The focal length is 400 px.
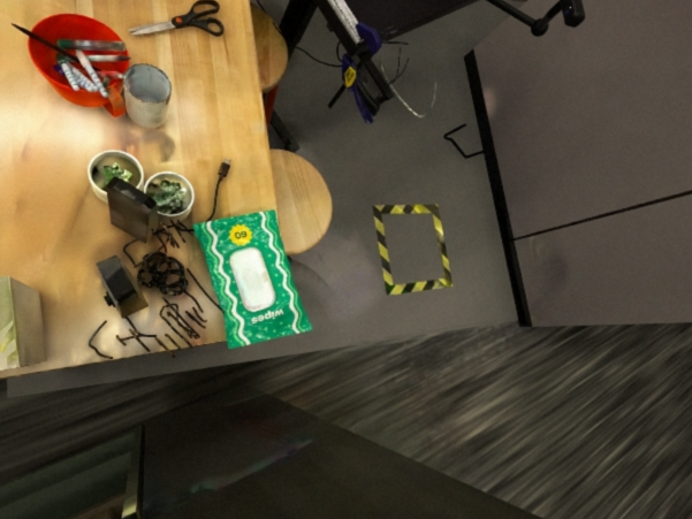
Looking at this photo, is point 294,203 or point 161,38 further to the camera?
point 294,203

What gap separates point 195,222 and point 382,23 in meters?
0.799

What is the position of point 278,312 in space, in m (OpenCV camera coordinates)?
(-0.128, 0.099, 0.736)

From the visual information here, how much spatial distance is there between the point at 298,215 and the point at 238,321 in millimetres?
538

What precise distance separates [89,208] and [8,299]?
23.7 cm

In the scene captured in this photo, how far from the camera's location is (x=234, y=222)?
75.5 cm

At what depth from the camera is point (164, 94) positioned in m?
0.727

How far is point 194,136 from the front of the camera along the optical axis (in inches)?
30.54

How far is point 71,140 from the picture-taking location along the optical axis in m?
0.679

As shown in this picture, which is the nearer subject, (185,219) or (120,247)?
(120,247)

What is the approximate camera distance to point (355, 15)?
3.523 feet

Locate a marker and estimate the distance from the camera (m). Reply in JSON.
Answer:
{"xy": [104, 46], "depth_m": 0.657}

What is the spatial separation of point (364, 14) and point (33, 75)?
2.638 ft

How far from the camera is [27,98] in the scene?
25.99 inches

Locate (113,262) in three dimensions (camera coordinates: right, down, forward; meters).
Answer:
(-0.325, 0.005, 0.546)

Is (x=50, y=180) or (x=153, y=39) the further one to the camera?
(x=153, y=39)

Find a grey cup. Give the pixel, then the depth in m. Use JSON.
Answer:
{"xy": [147, 92], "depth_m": 0.738}

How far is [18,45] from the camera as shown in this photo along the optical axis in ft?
2.196

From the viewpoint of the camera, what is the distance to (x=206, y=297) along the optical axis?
2.397ft
